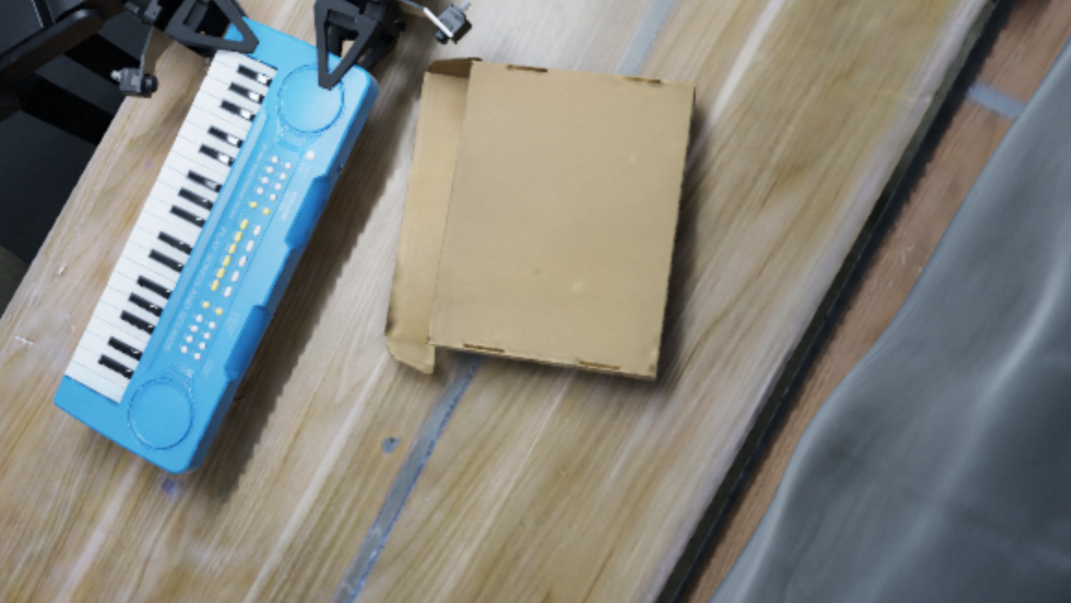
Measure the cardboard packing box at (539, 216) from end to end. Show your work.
Real span: about 28.1 cm
Endpoints: (519, 360), (560, 68)
Span in the image = sqrt((560 - 519)^2 + (360 - 68)^2) = 295 px
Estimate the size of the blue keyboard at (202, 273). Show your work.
Real span: about 42.6 cm
Endpoints: (121, 445), (311, 44)
Span in the image = sqrt((311 - 121)^2 + (445 - 44)^2) = 444 px
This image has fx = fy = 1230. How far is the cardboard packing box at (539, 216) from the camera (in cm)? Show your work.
Distance = focal length * real span / span in the image = 1230 * 28.1 / 295 = 117.2 cm
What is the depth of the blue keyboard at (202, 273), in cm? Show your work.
Distance = focal length * real span / span in the image = 1230 * 42.6 / 444 = 118.0 cm
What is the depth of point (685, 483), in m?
1.17
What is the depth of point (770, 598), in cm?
84.5
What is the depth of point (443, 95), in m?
1.25
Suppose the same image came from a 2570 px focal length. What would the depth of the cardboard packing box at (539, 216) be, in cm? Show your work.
Distance = focal length * real span / span in the image = 2570 * 28.1 / 295 = 244.8 cm
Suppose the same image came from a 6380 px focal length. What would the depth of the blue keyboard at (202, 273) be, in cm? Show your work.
Distance = focal length * real span / span in the image = 6380 * 42.6 / 444 = 612.1 cm
